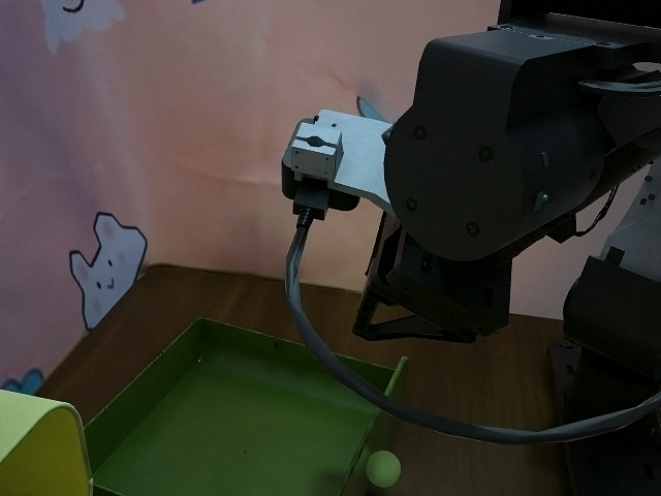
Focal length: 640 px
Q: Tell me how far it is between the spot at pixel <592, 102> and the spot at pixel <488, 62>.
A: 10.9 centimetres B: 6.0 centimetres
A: B
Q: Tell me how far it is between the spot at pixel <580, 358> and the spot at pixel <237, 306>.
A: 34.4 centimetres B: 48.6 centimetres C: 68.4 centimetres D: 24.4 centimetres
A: A
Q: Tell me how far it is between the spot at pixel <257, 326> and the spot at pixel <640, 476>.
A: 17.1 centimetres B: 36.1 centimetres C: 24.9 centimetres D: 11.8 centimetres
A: B
